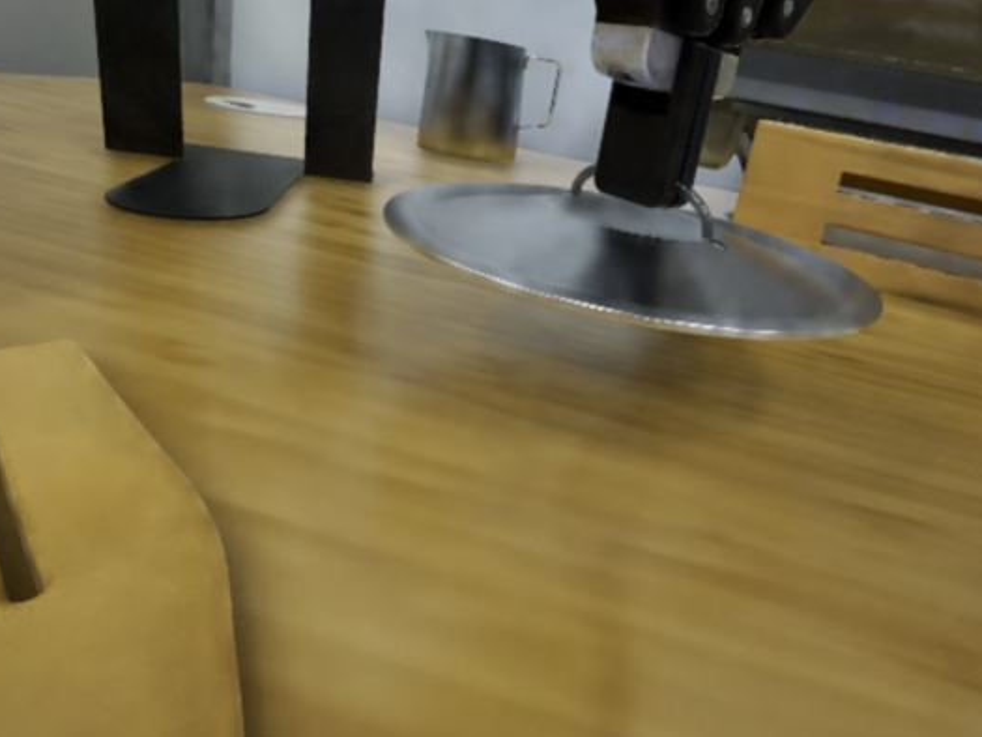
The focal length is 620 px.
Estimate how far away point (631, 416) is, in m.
0.140
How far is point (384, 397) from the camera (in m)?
0.129
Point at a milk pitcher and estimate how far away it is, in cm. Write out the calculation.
Position in the image: (461, 90)
Edge pixels: (473, 160), (495, 41)
Apparent size = √((495 − 473)² + (160 − 41)²) = 121 px
True size ≈ 8.4 cm
Distance from the camera = focal length × true size / apparent size = 620 × 8.4 / 121 = 43.0 cm
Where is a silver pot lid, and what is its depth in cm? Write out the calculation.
Position in the image: (464, 232)
Edge pixels: (389, 198), (878, 296)
Apparent size = √((878 − 389)² + (296 − 198)²) = 499 px
True size ≈ 11.6 cm
Distance from the camera = focal length × true size / apparent size = 620 × 11.6 / 499 = 14.4 cm
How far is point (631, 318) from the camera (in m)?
0.102
